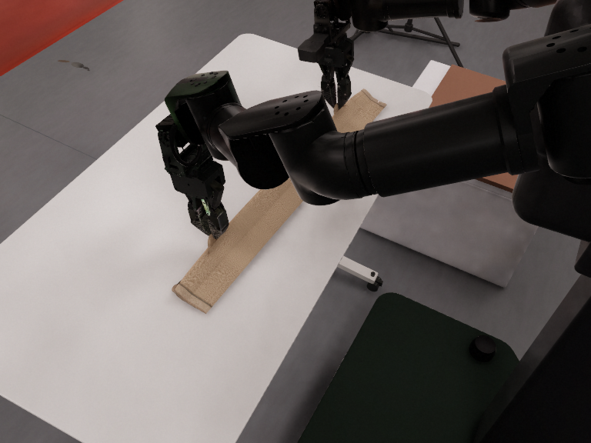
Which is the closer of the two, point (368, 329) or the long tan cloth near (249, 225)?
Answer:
the long tan cloth near (249, 225)
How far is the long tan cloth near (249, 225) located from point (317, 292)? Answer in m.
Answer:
0.20 meters
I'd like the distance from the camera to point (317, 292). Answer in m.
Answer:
1.13 meters
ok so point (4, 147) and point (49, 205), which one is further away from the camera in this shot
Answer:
point (4, 147)
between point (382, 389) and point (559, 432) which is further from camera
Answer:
point (382, 389)
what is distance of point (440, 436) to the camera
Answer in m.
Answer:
1.43 meters
